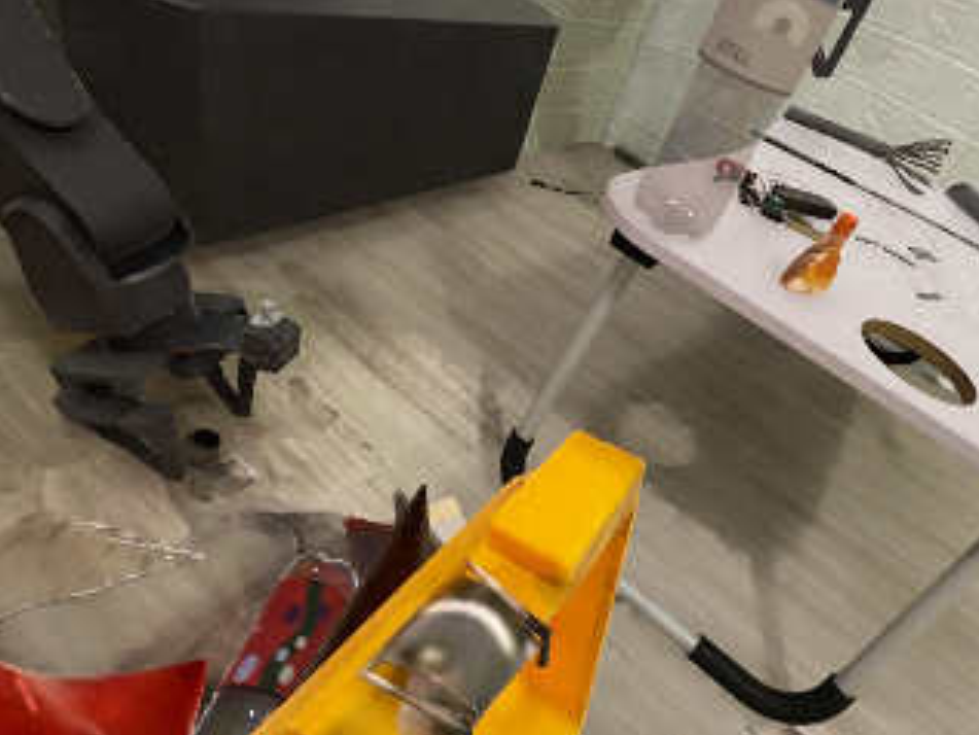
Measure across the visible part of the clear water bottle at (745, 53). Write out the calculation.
Physical span ≈ 5.8 cm
Opposite edges: (707, 34), (799, 80)
Span in the image = √((799 - 707)² + (80 - 34)²) = 103 px
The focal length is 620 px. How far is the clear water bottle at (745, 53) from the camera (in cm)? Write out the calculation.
Distance from the camera = focal length × physical span / span in the image = 620 × 5.8 / 103 = 34.9 cm
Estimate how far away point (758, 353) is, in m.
0.866
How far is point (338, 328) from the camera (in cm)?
61.5
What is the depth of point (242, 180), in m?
0.561
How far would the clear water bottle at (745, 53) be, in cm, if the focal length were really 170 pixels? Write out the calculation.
Distance from the camera = focal length × physical span / span in the image = 170 × 5.8 / 103 = 9.6 cm
